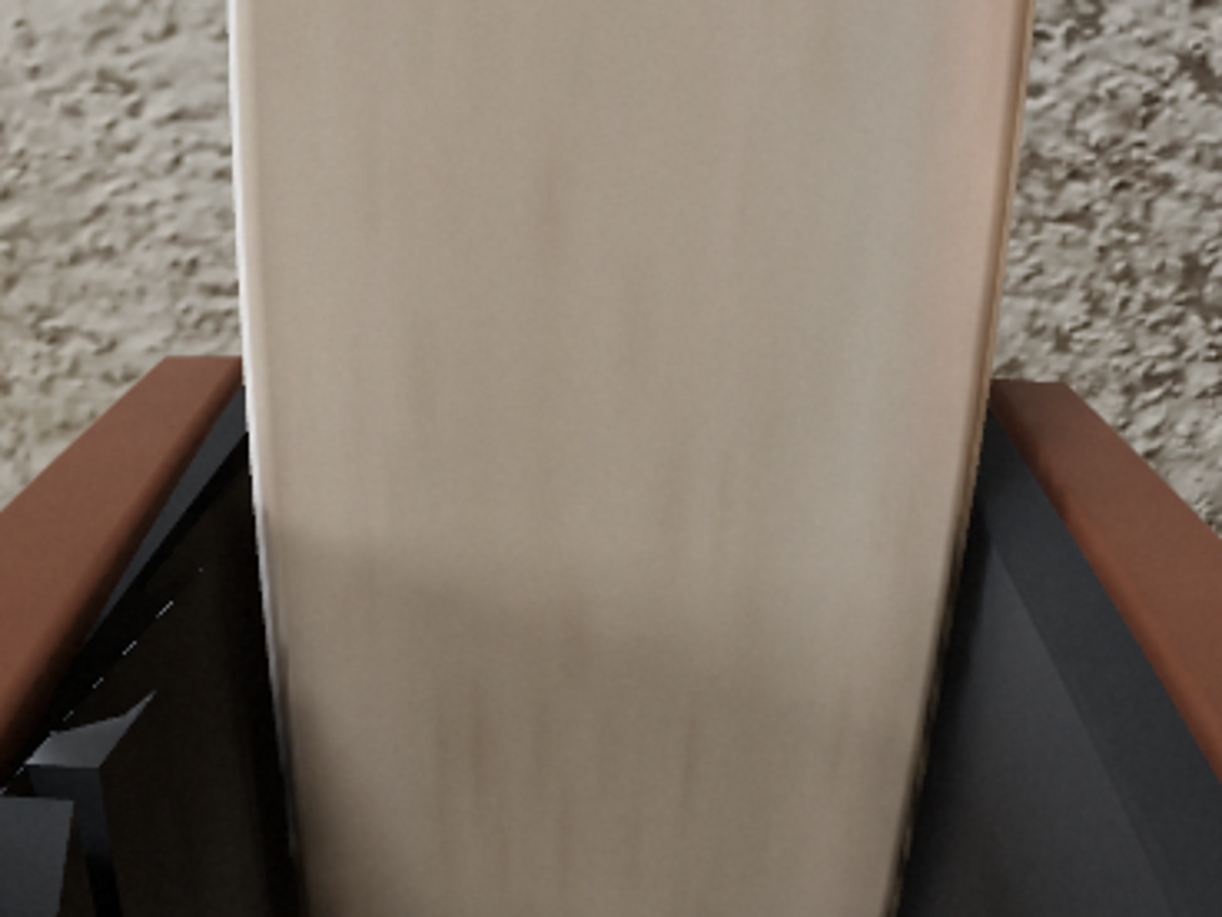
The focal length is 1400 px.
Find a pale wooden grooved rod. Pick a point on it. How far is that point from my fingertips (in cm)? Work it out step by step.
Where the fingertips would meet: at (608, 637), depth ≈ 6.6 cm
Pale wooden grooved rod: at (556, 134), depth ≈ 4.1 cm
Ahead = object depth − fingertip depth = 4.1 − 6.6 = -2.5 cm
Right of the fingertips ≈ -0.1 cm
Down from the fingertips ≈ -1.7 cm
Total distance = √(ahead² + right² + down²) = √((-2.5)² + (-0.1)² + (-1.7)²) = 3.0 cm
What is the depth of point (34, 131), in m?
0.462
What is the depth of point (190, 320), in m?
0.499
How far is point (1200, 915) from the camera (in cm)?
3.0
